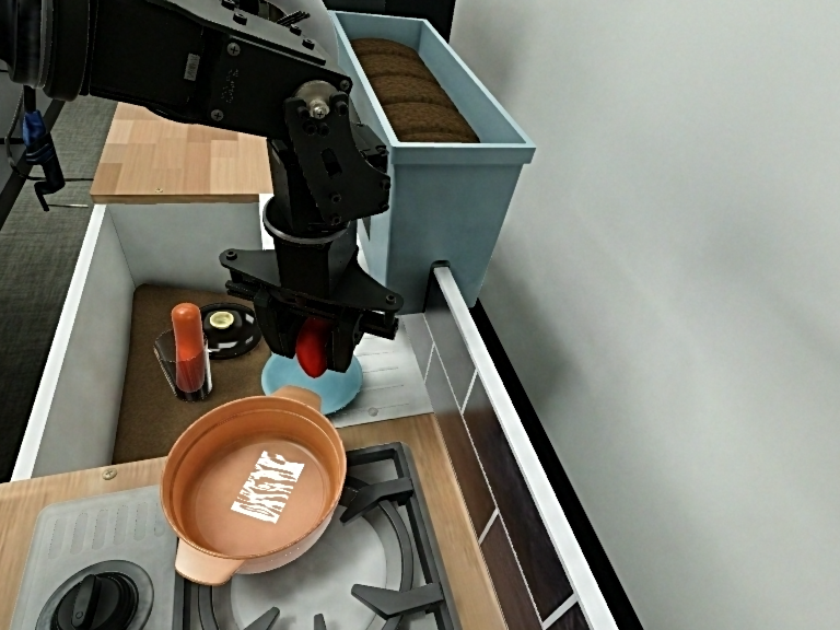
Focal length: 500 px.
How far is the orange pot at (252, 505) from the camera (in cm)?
27.0
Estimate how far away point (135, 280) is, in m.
0.588
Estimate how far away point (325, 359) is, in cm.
30.5
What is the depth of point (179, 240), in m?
0.569
